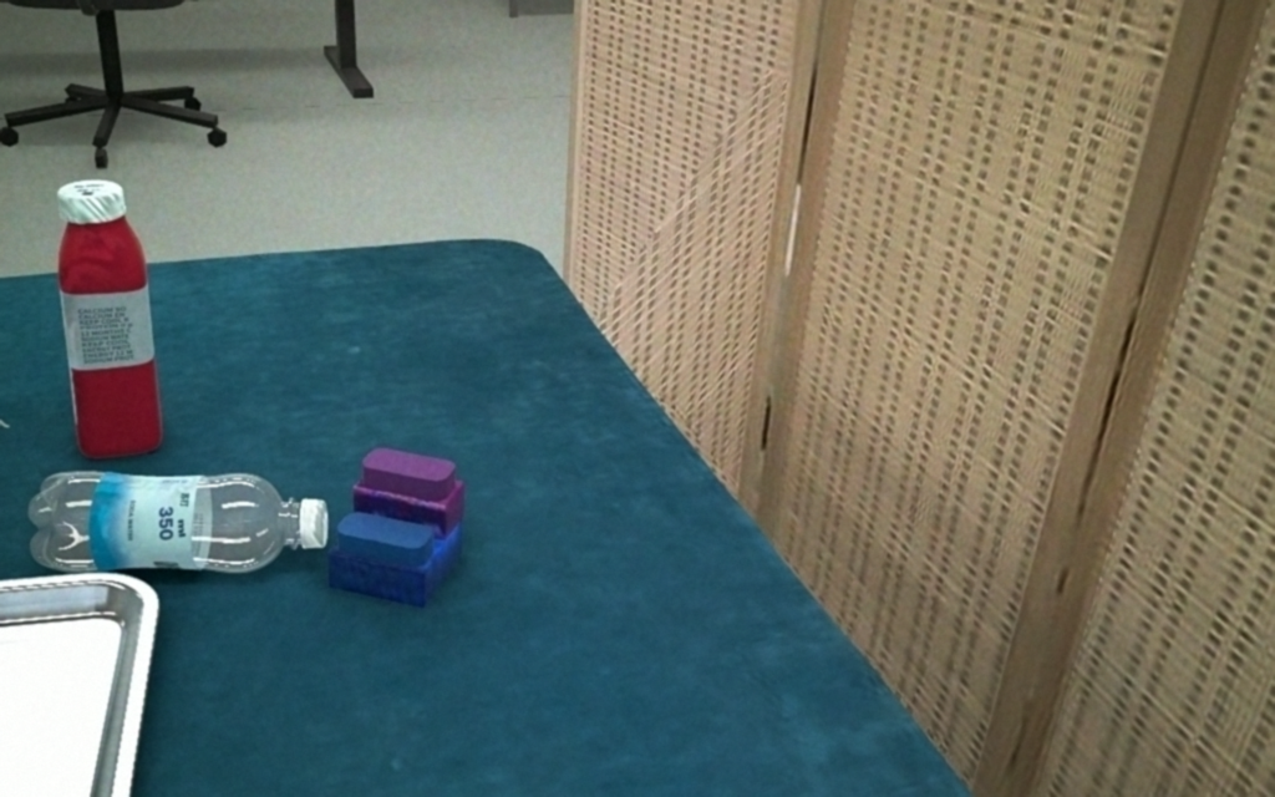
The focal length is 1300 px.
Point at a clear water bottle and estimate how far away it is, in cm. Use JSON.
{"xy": [240, 516], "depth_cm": 76.6}
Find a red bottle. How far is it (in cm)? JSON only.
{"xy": [112, 335], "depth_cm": 86.4}
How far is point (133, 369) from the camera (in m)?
0.881
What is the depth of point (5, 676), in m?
0.702
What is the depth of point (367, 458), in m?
0.800
